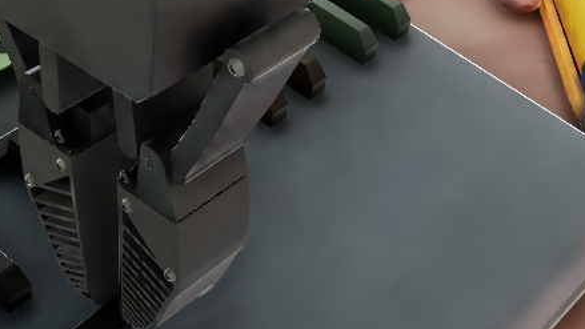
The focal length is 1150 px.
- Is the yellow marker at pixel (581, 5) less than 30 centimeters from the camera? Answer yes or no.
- No.
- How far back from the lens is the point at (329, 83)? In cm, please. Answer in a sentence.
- The depth is 46.9 centimeters.
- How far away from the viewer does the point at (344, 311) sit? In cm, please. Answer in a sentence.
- I'd say 38.8 centimeters.
